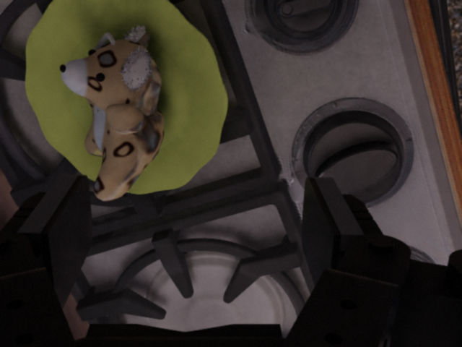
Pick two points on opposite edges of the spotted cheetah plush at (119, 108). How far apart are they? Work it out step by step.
Actual size ≈ 5.9 cm
Opposite edges: (100, 39), (139, 175)
Size in pixels = √((139 − 100)² + (175 − 39)²) = 141 px
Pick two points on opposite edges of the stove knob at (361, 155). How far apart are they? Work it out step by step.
Actual size ≈ 4.6 cm
Opposite edges: (312, 131), (399, 174)
Size in pixels = √((399 − 312)² + (174 − 131)²) = 97 px
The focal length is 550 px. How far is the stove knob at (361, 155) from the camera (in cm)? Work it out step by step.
Distance from the camera = focal length × actual size / size in pixels = 550 × 4.6 / 97 = 26.1 cm
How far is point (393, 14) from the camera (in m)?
0.247
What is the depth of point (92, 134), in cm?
24.2
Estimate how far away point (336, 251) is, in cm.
12.0
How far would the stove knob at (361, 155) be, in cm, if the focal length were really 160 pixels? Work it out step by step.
Distance from the camera = focal length × actual size / size in pixels = 160 × 4.6 / 97 = 7.6 cm
